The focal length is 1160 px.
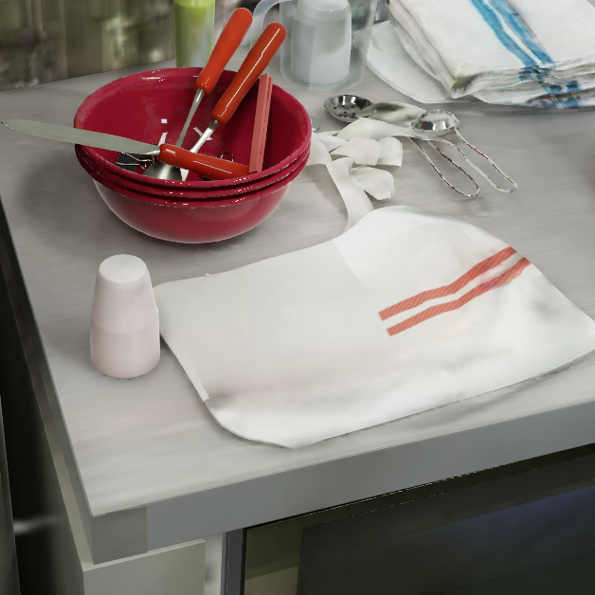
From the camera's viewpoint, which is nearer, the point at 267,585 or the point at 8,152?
the point at 267,585

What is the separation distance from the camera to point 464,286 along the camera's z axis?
2.491 feet

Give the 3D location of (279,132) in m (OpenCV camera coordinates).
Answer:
(-0.013, -0.119, 0.836)

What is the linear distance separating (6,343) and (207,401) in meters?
0.309

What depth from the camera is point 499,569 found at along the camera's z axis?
0.857m

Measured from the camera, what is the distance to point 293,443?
652mm

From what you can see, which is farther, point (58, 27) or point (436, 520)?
point (58, 27)

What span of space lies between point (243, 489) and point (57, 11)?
48.4 cm

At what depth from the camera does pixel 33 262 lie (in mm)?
774

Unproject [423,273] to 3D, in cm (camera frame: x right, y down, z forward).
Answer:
(8.3, -1.6, 77.1)

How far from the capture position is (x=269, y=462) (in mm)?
644

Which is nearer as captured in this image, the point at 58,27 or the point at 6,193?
the point at 6,193

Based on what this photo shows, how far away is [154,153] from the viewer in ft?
2.548

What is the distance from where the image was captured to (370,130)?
89.4 cm

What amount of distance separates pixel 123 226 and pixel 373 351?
8.37 inches

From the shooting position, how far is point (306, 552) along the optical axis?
0.758 meters

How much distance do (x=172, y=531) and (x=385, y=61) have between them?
1.755 feet
